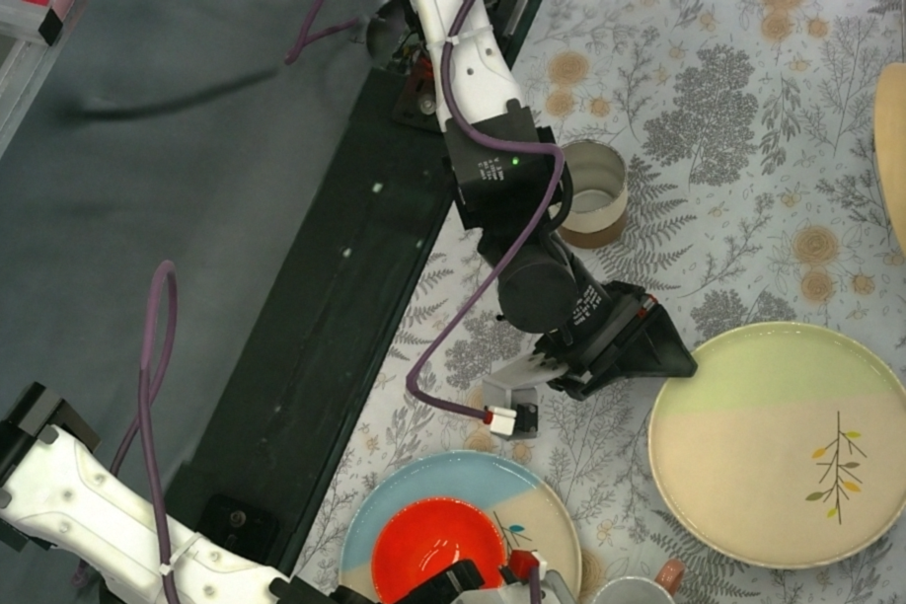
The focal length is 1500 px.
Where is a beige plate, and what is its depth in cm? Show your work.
Pixel: (762, 443)
Edge pixels: (776, 320), (776, 568)
Apparent size = 568 - 320 = 248 px
Physical size ≈ 20.7 cm
Distance from the camera = focal length · physical size / apparent size = 1500 · 20.7 / 248 = 125.2 cm
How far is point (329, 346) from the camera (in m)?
1.403
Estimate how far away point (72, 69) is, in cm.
160.0
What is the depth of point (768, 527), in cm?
116.2
